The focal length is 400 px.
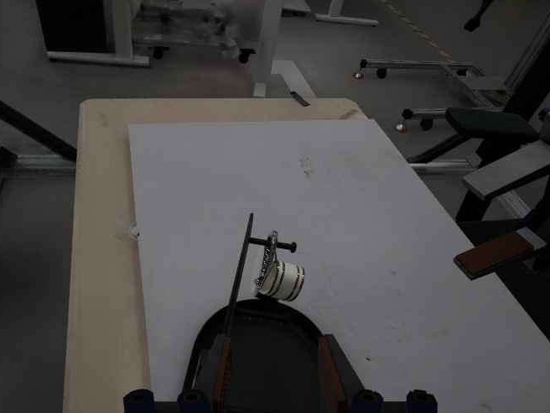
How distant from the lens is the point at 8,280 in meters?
1.137

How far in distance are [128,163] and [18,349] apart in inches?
27.20

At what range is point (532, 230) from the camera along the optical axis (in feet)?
1.111

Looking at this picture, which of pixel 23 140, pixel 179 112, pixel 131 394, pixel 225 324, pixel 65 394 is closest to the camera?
pixel 131 394

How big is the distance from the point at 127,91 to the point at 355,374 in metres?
2.028

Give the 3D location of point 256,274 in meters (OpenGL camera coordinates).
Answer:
(-0.016, -0.060, -0.357)

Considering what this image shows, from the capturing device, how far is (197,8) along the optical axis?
74.21 inches

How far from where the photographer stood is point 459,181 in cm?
188.1

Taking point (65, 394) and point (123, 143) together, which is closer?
point (65, 394)

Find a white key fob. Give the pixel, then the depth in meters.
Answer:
[270,281], 0.276 meters

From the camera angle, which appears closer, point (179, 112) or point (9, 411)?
point (179, 112)

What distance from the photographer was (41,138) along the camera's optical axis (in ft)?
4.564

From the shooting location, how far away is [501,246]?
0.319 meters

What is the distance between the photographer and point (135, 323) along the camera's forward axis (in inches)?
18.67

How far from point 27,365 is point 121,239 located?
68.8 centimetres

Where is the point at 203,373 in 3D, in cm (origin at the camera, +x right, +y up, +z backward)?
(-2.9, -6.8, -16.2)

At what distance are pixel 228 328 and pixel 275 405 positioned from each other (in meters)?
0.204

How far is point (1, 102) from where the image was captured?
1291 mm
